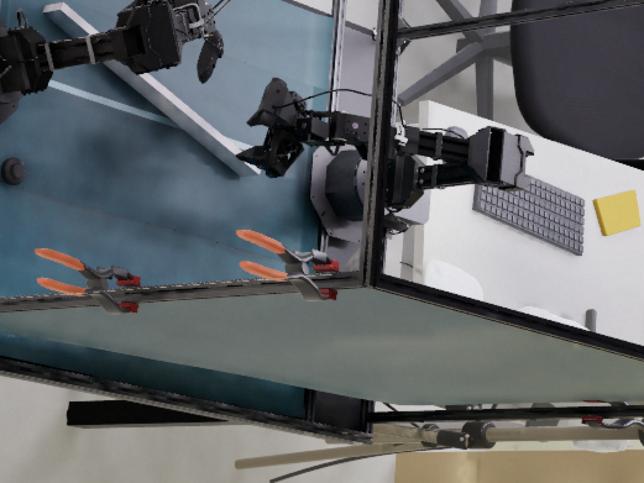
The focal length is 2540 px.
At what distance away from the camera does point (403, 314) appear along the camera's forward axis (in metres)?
3.560

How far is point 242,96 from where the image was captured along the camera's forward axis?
459.1 centimetres

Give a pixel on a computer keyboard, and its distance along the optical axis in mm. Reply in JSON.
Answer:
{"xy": [532, 208], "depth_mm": 5226}

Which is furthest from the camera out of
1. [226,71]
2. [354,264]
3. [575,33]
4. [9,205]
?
[575,33]

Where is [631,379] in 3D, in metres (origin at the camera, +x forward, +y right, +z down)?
(4.058, 0.494, 0.221)

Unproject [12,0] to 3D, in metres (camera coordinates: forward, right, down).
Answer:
(4.186, -0.510, -0.398)

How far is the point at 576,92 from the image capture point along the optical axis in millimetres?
5855

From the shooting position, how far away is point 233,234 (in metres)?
4.548

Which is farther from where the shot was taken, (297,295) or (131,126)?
(131,126)

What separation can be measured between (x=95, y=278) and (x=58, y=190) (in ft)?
2.564

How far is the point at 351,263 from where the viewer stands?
3.269m

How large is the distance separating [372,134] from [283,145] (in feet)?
3.570

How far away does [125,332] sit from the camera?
395.2 centimetres

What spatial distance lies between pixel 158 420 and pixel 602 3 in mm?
1223

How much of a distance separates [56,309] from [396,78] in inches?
55.34

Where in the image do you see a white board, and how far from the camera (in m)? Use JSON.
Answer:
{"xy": [153, 87], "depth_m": 4.357}

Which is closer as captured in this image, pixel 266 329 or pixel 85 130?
pixel 266 329

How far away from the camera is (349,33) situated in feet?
15.838

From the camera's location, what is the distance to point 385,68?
3.296 meters
